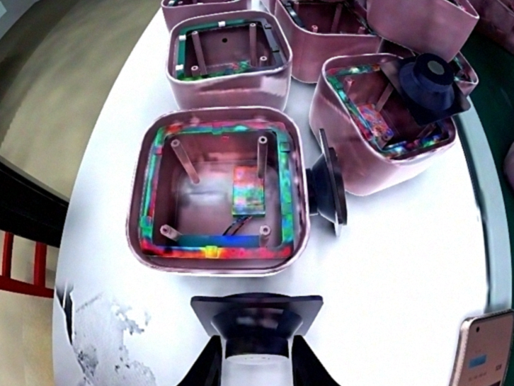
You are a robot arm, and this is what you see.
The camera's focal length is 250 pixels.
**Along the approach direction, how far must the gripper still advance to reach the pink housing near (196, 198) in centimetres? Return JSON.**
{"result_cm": 8.4}

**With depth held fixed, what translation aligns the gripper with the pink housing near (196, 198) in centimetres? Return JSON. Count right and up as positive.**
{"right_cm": -4.0, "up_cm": 3.8}

